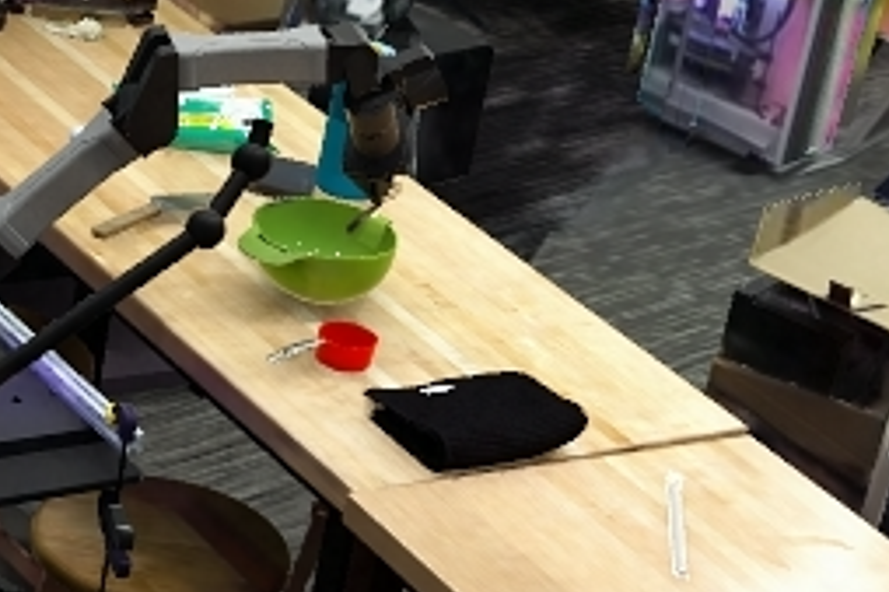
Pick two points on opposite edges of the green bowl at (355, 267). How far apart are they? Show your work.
Real size ≈ 18.1 cm
Edge pixels: (252, 227), (388, 272)
Size in pixels = √((388 - 252)² + (272 - 227)²) = 143 px
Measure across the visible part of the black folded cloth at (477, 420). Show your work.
Real size ≈ 23.6 cm
Edge pixels: (386, 434), (580, 405)
Size in pixels = √((580 - 386)² + (434 - 405)²) = 196 px
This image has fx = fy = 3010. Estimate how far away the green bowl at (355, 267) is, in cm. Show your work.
Distance from the camera = focal length × real size / size in pixels = 3010 × 18.1 / 143 = 381.0 cm
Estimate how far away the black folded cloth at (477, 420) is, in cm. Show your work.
Distance from the camera = focal length × real size / size in pixels = 3010 × 23.6 / 196 = 362.4 cm
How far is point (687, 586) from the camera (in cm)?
335.6
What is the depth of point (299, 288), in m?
3.78
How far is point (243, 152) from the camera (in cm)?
303.9
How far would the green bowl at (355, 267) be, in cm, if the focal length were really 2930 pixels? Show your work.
Distance from the camera = focal length × real size / size in pixels = 2930 × 18.1 / 143 = 370.9 cm
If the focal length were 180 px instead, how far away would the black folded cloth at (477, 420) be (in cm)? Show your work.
Distance from the camera = focal length × real size / size in pixels = 180 × 23.6 / 196 = 21.7 cm
